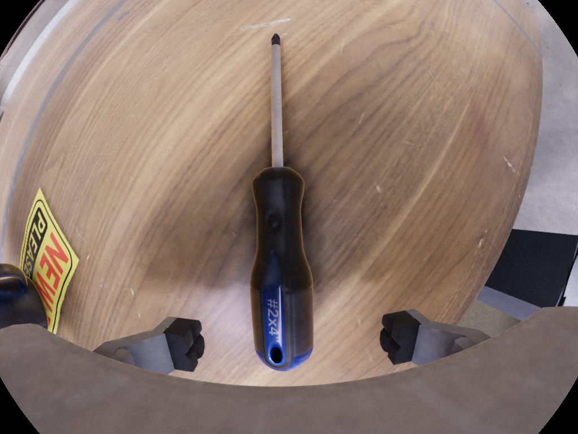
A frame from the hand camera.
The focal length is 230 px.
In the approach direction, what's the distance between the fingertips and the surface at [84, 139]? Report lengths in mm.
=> 48 mm
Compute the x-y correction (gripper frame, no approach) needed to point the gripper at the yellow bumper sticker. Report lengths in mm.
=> 242 mm to the left; 34 mm up
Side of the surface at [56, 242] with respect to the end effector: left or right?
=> left
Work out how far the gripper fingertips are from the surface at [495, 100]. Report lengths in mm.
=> 260 mm
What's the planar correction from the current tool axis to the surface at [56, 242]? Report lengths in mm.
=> 214 mm to the left; 25 mm up
